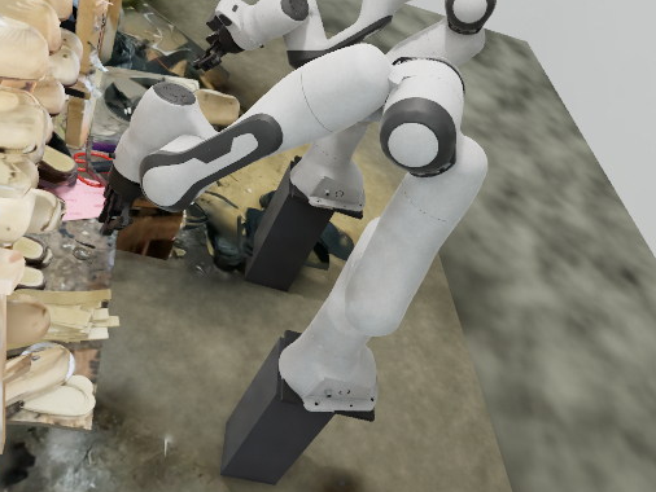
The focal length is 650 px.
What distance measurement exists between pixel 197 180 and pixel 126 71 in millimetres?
961

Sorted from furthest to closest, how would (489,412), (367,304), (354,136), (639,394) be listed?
1. (639,394)
2. (489,412)
3. (354,136)
4. (367,304)

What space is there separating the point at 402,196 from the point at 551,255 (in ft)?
6.121

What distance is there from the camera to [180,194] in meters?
0.992

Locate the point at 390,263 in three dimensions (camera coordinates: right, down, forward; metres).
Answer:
(0.101, 0.028, 1.041)

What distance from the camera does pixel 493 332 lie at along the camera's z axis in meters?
2.253

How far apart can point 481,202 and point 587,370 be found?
81.1cm

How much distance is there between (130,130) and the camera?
1077 millimetres

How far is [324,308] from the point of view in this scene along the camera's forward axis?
3.992 ft

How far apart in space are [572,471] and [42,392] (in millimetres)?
1565

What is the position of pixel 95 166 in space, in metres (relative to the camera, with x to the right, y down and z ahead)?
(-0.523, -0.179, 1.456)

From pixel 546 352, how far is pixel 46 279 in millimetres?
1700

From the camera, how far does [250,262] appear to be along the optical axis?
1963 millimetres

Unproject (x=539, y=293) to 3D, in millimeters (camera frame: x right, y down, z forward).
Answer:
(809, 180, 2490)

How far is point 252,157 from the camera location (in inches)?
37.27

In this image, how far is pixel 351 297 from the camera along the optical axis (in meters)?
1.060

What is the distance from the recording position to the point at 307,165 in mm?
1708

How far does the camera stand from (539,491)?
1888mm

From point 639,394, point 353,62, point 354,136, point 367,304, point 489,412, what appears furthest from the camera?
point 639,394

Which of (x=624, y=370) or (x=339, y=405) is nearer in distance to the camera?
(x=339, y=405)

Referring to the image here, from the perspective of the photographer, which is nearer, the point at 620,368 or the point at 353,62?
the point at 353,62

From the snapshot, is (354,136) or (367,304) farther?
(354,136)

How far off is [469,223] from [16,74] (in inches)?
79.88
